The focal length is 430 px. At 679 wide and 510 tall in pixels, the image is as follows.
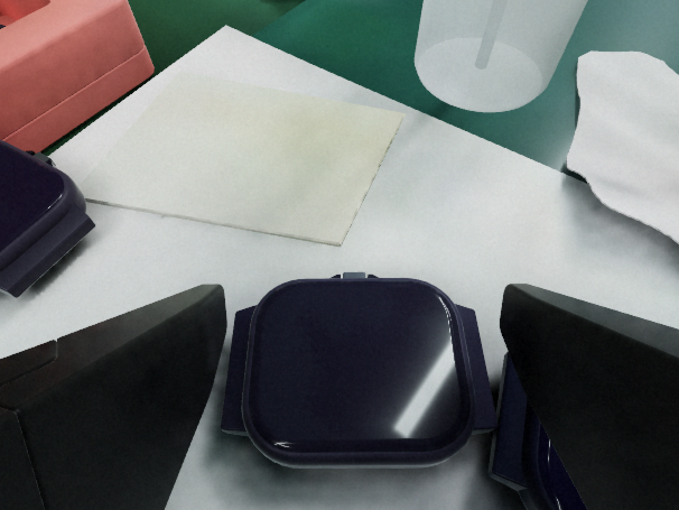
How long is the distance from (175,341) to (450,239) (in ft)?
0.30

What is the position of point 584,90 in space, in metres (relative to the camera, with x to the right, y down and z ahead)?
(0.100, -0.067, 0.176)

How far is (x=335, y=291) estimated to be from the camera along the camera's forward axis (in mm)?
106

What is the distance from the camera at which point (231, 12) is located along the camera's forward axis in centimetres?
23.7

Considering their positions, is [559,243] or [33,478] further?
[559,243]

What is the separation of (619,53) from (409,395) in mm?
189

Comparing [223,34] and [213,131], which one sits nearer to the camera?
[213,131]

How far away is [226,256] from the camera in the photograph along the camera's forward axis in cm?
13.0

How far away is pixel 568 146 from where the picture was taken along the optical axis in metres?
0.16

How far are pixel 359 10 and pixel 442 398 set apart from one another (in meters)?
0.19

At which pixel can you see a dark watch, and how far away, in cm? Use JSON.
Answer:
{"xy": [344, 377], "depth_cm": 9.5}

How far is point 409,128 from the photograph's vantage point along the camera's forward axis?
0.523 ft

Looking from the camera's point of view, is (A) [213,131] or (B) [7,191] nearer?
(B) [7,191]

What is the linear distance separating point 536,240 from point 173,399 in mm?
112

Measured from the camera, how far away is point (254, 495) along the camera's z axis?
3.76 inches

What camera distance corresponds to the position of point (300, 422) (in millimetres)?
90

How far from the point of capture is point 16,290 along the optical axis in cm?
11.5

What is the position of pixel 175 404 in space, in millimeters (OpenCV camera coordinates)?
(-25, 22, 65)
